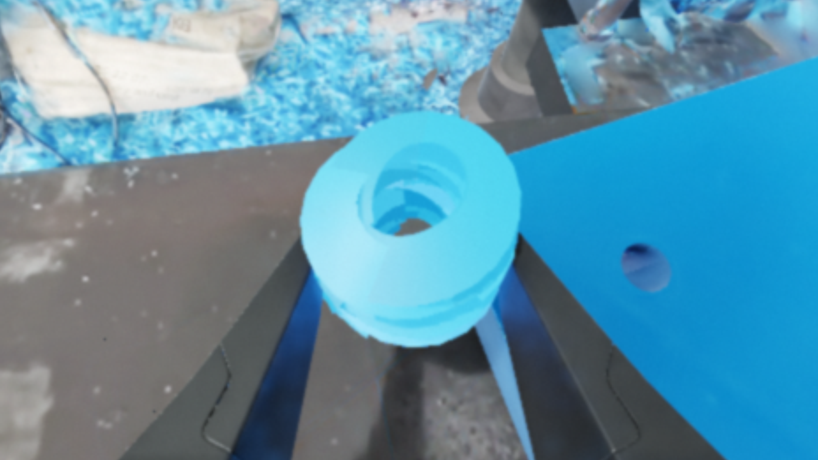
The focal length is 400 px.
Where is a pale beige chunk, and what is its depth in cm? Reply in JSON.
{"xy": [115, 16], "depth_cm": 70.0}
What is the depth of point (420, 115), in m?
0.09
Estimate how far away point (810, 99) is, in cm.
18.6
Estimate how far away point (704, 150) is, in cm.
17.5
